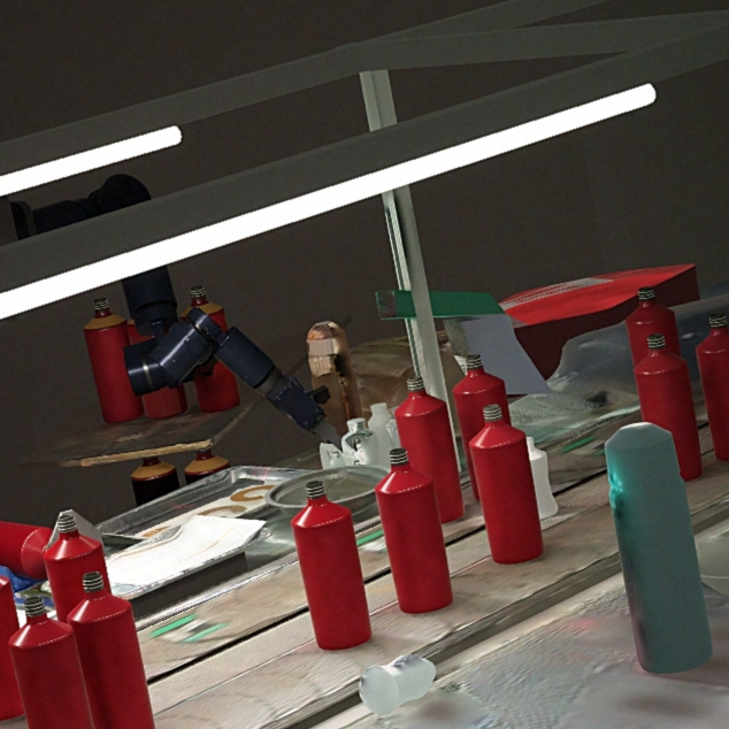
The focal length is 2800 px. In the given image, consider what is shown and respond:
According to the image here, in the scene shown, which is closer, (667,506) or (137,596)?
(667,506)

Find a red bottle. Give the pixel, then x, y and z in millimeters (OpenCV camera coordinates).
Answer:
[401, 518], at (48, 199, 3622)

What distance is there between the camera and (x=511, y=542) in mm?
3786

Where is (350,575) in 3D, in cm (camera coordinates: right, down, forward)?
(-1.8, 26.8, 355.0)

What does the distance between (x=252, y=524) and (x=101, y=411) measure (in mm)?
844

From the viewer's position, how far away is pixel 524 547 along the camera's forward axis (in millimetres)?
3788

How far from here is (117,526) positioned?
4.418m

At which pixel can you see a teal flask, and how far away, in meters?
(658, 529), 3.243 meters

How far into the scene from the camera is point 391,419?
173.52 inches

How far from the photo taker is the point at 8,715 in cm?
353.8

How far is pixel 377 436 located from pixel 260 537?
1.423 feet

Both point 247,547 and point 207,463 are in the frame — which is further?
point 207,463

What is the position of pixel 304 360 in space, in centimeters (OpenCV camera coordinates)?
(-11.0, -0.7, 511.3)

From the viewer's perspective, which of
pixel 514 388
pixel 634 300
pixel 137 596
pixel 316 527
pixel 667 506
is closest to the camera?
pixel 667 506

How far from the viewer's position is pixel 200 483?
4545mm

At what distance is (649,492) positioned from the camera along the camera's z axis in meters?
3.237

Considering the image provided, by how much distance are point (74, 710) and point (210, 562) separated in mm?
748

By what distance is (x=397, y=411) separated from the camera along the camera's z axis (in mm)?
4052

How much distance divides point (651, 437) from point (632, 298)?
5.405 feet
